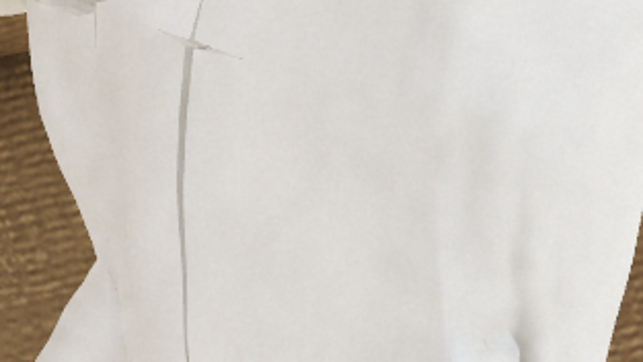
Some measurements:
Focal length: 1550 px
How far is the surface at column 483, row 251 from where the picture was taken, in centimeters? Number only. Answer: 15.7
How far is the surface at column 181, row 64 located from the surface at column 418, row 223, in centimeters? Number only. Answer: 3.8
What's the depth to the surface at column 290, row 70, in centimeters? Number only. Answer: 16.7
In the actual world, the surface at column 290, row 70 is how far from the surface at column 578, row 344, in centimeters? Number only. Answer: 4.1
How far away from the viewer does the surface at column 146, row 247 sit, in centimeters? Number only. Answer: 19.7
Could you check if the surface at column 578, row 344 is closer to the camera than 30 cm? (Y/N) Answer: Y
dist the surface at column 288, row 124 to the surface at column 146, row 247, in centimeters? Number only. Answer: 3.8
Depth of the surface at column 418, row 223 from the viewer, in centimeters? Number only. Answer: 15.9
